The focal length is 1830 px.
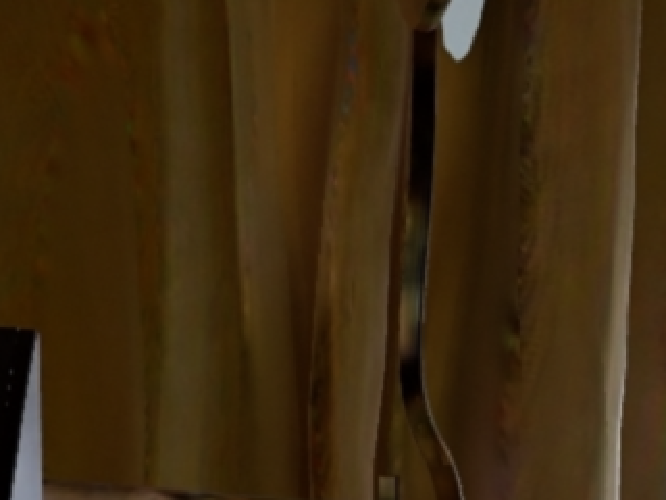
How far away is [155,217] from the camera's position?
0.940m

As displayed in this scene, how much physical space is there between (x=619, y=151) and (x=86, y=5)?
0.289 metres

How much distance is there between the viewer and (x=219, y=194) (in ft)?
3.211

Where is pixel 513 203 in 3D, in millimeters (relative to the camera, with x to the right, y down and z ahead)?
(93, -24, 958)

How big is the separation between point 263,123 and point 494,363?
0.195 metres

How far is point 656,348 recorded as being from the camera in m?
1.029

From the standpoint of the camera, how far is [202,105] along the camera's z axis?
96.7 centimetres

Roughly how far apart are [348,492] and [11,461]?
79.8 cm

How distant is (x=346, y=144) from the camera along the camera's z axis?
3.002 ft

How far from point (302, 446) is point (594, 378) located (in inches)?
8.11

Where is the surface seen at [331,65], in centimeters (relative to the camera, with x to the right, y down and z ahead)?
(-0.1, -10.0, 101.2)

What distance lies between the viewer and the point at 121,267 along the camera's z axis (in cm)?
98.8

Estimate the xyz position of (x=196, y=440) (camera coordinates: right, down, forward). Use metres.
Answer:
(-0.072, 0.101, 0.964)

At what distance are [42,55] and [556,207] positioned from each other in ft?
1.010

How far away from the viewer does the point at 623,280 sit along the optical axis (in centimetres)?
95.0

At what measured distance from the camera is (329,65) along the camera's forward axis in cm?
101.8

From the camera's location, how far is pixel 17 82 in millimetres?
1061
